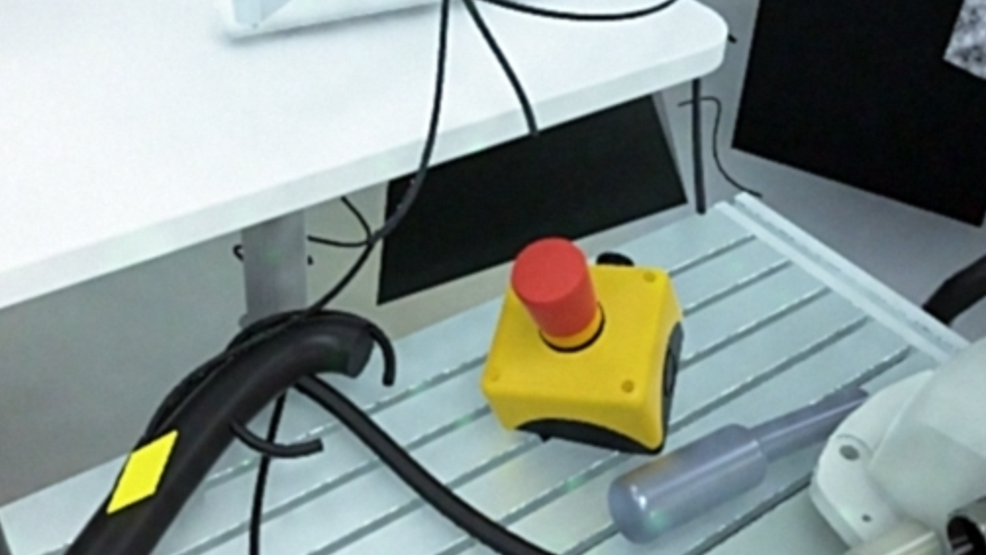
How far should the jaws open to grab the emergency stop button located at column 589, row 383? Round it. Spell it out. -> four inches
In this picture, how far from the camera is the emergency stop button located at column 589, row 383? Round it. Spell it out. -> twenty inches
